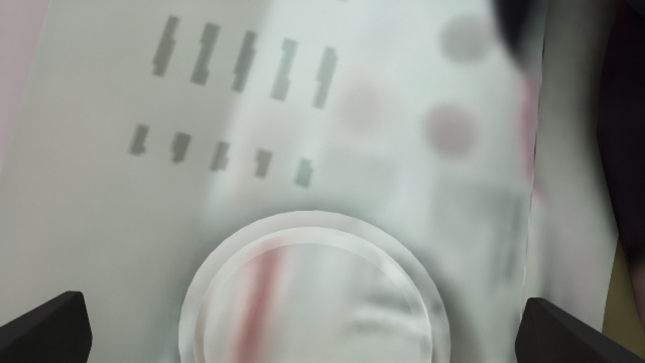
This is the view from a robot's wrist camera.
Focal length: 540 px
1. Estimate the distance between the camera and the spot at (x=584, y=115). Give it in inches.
6.3 inches.
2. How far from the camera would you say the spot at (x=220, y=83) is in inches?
6.5 inches.
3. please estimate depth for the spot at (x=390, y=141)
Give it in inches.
6.4 inches.
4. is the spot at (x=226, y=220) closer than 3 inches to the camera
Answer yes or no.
No.
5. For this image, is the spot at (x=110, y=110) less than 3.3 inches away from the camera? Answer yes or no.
No.
